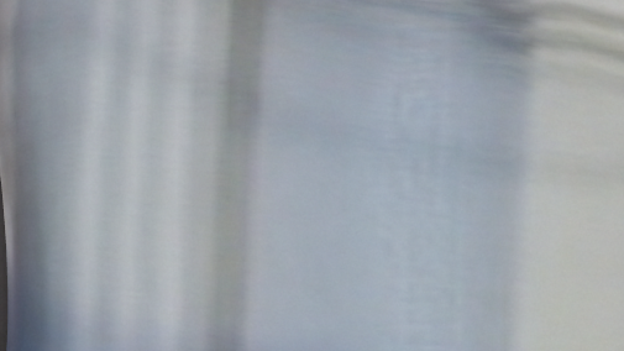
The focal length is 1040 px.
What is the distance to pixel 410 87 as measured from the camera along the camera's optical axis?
0.517ft

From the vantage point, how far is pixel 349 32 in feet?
0.51

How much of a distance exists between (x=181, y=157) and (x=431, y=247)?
4.1 cm

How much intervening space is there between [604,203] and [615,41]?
2.8cm

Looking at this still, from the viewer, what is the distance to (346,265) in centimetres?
15.0

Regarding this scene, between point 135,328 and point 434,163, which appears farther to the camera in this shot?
point 434,163

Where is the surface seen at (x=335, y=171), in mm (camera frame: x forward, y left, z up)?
(151, -3, 1)

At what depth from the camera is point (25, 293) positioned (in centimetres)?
13.7

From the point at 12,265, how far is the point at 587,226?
0.09m

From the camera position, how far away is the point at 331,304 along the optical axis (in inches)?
5.84

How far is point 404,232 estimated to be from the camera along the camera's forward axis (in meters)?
0.15

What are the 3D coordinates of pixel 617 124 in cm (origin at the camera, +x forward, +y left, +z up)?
(17.1, -5.0, 0.8)

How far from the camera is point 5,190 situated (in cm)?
14.5

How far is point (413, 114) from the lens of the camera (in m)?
0.16

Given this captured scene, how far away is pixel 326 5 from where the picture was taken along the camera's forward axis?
0.503ft

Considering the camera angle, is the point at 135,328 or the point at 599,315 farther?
the point at 599,315

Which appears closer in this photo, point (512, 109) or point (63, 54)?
point (63, 54)

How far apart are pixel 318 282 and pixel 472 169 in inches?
1.23

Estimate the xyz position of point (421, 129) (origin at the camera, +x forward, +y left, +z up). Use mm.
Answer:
(157, -17, 7)

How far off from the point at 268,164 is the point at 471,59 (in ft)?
0.13
